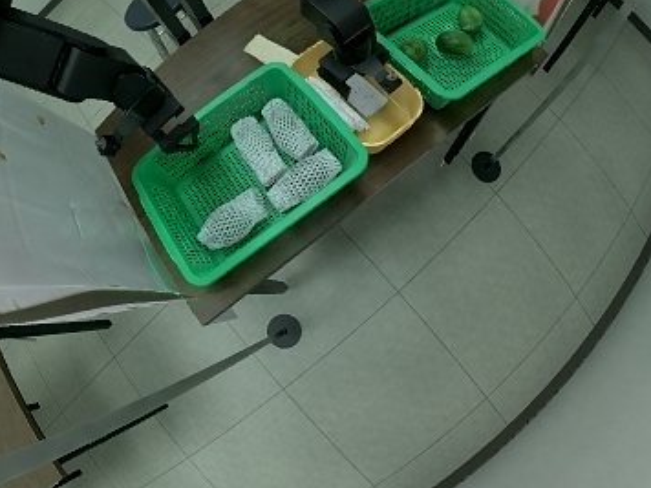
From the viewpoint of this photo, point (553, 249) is 4.2 feet away.
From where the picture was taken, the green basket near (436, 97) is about 1.8 feet away.
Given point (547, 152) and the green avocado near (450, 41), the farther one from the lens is point (547, 152).
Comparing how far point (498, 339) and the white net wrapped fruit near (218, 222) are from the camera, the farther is point (498, 339).
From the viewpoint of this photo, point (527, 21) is 1.7 feet away.
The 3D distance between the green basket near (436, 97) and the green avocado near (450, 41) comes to 0.5 feet.
